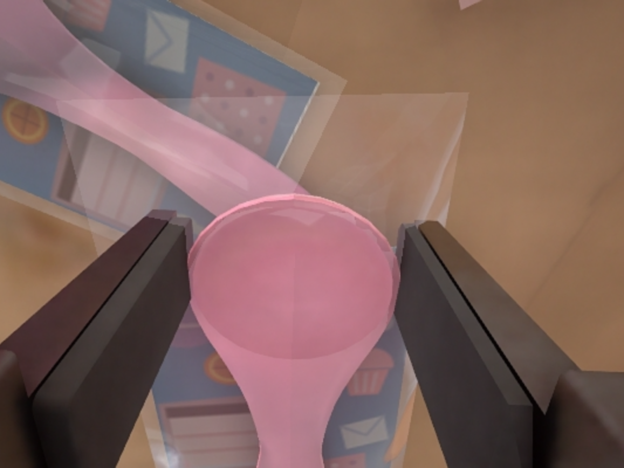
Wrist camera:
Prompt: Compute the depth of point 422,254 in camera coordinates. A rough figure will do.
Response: 6 centimeters.

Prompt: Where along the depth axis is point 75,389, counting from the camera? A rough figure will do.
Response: 3 centimeters.

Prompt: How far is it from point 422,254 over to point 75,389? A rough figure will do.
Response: 5 centimeters.

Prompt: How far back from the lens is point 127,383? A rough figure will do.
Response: 5 centimeters.

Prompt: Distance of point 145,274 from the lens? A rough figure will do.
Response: 5 centimeters.

